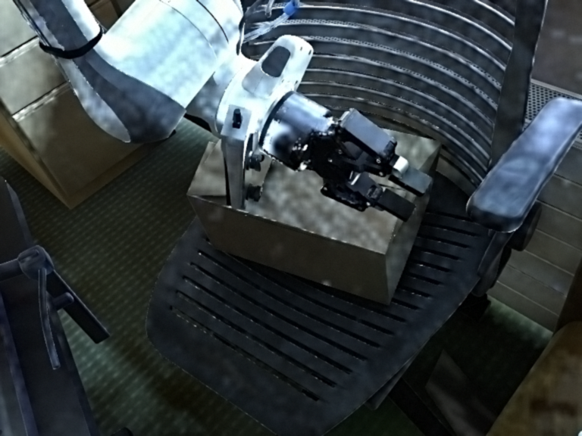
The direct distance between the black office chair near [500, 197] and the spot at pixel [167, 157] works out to one hundred forty-one centimetres.
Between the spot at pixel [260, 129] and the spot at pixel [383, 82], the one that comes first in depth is the spot at pixel [260, 129].
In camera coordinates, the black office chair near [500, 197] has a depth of fifty-three centimetres.
